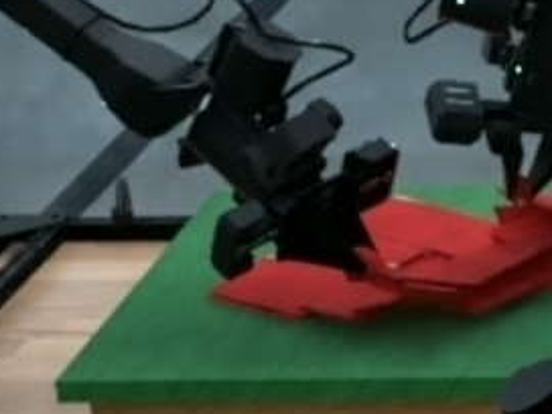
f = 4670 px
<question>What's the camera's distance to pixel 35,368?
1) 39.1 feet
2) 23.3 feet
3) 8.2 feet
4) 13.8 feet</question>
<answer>4)</answer>
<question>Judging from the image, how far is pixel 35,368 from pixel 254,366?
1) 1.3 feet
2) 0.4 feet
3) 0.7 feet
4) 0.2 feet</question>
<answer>1)</answer>
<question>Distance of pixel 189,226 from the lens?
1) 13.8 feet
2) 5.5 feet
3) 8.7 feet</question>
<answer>1)</answer>
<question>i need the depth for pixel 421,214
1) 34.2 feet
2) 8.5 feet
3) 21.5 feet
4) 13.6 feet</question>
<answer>4)</answer>
